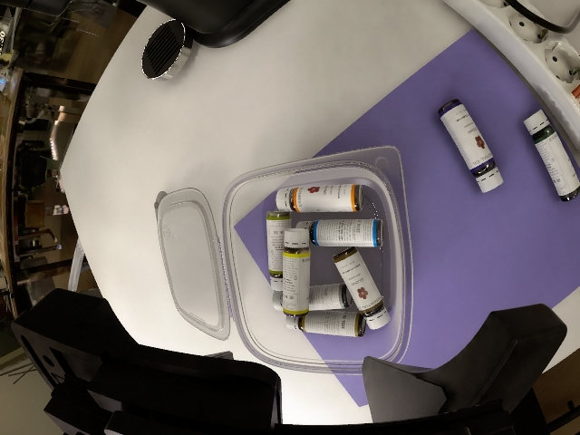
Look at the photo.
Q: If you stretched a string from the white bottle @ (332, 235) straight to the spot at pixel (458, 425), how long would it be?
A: 21 centimetres or so.
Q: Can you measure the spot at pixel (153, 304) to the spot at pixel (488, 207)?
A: Around 47 centimetres, point to point.
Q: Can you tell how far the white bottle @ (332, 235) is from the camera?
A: About 24 centimetres.
